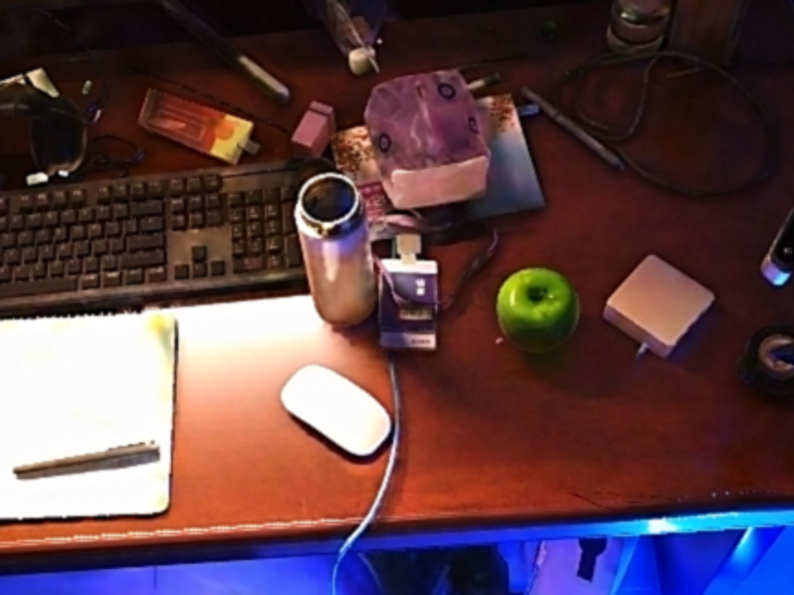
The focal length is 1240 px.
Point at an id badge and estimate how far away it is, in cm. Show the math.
Location: (397, 331)
Endpoints: (379, 311), (437, 311)
Size in pixels = 437 - 379 = 58 px
True size: about 5.9 cm
Distance from the camera = focal length * true size / size in pixels = 1240 * 5.9 / 58 = 126.1 cm
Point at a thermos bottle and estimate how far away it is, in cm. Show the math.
Location: (344, 263)
Endpoints: (303, 254), (371, 246)
Size in pixels = sqrt((371 - 303)^2 + (254 - 246)^2) = 68 px
True size: about 6.4 cm
Distance from the camera = focal length * true size / size in pixels = 1240 * 6.4 / 68 = 116.7 cm
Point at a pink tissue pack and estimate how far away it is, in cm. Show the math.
Location: (401, 122)
Endpoints: (412, 75), (444, 203)
Size in pixels = sqrt((444 - 412)^2 + (203 - 75)^2) = 132 px
True size: about 14.0 cm
Distance from the camera = focal length * true size / size in pixels = 1240 * 14.0 / 132 = 131.5 cm
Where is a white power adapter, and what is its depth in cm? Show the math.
Location: (649, 302)
Endpoints: (631, 335), (684, 273)
Size in pixels = sqrt((684 - 631)^2 + (335 - 273)^2) = 82 px
True size: about 8.2 cm
Distance from the camera = focal length * true size / size in pixels = 1240 * 8.2 / 82 = 124.0 cm
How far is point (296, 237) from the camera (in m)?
1.295
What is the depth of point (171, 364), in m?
1.261
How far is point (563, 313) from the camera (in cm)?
118.2
